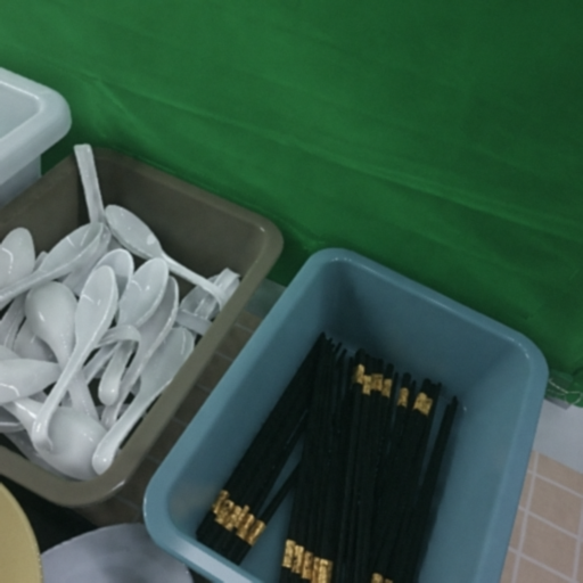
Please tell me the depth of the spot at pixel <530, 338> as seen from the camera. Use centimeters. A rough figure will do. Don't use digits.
fifty-three centimetres

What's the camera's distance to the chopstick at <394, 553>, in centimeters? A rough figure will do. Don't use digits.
forty-five centimetres

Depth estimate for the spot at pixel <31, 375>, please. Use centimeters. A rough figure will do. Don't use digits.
forty-four centimetres

